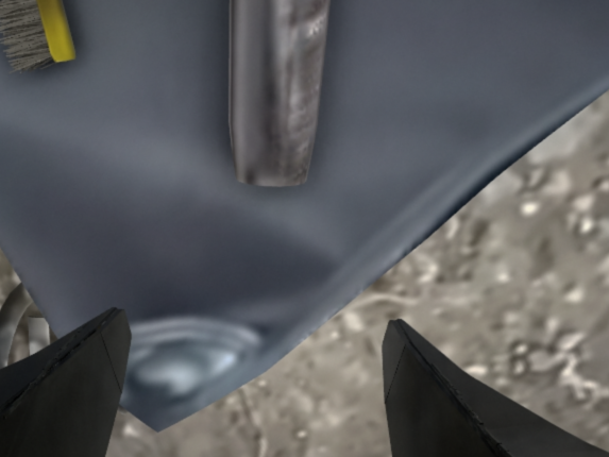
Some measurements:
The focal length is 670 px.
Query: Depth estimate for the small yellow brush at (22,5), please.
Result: 208 millimetres
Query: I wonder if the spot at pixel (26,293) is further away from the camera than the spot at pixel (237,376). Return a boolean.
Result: True
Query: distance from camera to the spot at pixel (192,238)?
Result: 225 millimetres
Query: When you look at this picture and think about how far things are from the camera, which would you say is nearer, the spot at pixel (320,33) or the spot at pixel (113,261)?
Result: The spot at pixel (320,33)
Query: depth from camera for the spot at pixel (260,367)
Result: 224 millimetres
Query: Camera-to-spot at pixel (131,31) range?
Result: 221 millimetres
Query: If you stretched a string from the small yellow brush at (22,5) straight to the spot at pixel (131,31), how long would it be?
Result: 34 millimetres
